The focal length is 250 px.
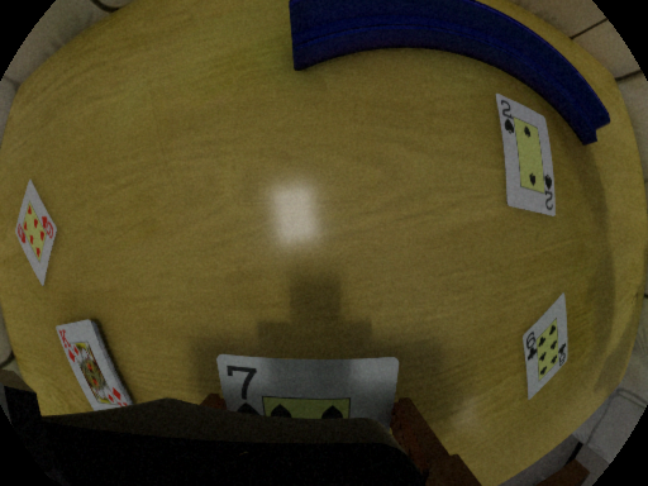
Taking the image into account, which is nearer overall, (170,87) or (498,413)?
(170,87)

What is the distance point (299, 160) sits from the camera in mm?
125

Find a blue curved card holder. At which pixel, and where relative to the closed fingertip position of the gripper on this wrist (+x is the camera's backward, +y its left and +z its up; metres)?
(309,23), offset (-0.022, 0.002, 0.183)

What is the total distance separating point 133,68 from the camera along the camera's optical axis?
11.5 centimetres

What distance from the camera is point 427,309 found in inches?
5.21

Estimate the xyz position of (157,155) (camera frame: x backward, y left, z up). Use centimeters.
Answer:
(-12.0, 10.0, 5.3)

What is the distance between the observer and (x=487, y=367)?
13.8 centimetres

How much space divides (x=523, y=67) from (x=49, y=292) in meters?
0.430

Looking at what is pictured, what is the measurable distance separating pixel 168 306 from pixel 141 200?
0.066 metres

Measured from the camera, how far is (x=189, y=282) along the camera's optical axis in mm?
124

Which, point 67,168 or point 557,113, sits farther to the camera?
point 557,113

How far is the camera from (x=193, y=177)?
0.402 feet

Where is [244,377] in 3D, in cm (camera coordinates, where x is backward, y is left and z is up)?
(-7.4, 2.7, -4.6)

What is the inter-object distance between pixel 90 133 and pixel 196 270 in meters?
0.144

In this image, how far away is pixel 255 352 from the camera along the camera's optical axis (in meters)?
0.128

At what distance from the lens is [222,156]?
0.123 meters

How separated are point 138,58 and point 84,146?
78 millimetres
